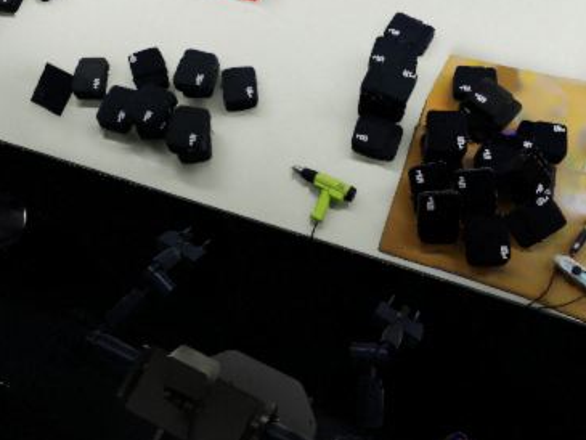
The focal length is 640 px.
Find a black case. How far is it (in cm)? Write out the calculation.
Position in the image: (376, 134)
Edge pixels: (353, 130), (399, 146)
Apparent span = sqrt((399 - 353)^2 + (146 - 130)^2) = 49 px
Physical span: about 18.2 cm
Distance = focal length * physical span / apparent span = 640 * 18.2 / 49 = 237.7 cm
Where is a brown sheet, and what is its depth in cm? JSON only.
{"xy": [525, 283], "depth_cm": 219.4}
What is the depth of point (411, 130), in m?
2.47
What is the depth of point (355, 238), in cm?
231.0
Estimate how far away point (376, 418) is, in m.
1.84
